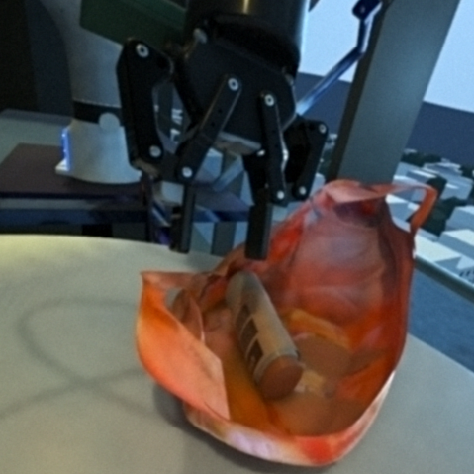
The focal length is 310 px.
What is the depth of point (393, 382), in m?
0.269
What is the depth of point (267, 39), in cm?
16.9
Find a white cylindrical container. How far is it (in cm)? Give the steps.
Location: (257, 319)
Endpoints: (247, 283), (286, 396)
Apparent span = sqrt((286 - 247)**2 + (396 - 283)**2) = 120 px
True span ~ 10.0 cm
Depth = focal length * true span / apparent span = 310 * 10.0 / 120 = 25.8 cm
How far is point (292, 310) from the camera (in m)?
0.338
